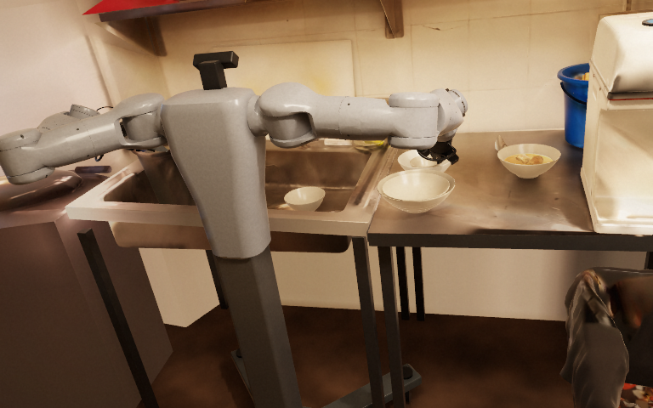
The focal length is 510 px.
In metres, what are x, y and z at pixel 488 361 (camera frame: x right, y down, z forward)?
(0.654, 0.637, 2.044)

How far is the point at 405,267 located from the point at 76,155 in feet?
4.808

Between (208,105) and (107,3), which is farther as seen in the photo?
(107,3)

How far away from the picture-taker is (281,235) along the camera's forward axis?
1557 mm

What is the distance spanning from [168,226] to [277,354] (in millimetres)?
557

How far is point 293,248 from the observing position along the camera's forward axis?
61.79 inches

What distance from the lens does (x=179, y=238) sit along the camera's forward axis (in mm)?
1669

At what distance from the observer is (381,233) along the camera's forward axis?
4.331 feet

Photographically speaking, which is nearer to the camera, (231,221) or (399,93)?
(399,93)

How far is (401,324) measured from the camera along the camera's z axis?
231.7 centimetres

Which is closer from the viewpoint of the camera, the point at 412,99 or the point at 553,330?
the point at 412,99

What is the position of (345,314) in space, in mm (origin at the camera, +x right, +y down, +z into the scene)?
(92, 533, 2431)

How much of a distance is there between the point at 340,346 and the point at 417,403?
0.454 m

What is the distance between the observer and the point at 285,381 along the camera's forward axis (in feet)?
4.950

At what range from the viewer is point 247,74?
2026 millimetres

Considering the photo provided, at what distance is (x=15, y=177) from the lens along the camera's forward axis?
1124 millimetres

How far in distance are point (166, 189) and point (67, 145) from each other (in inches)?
29.31
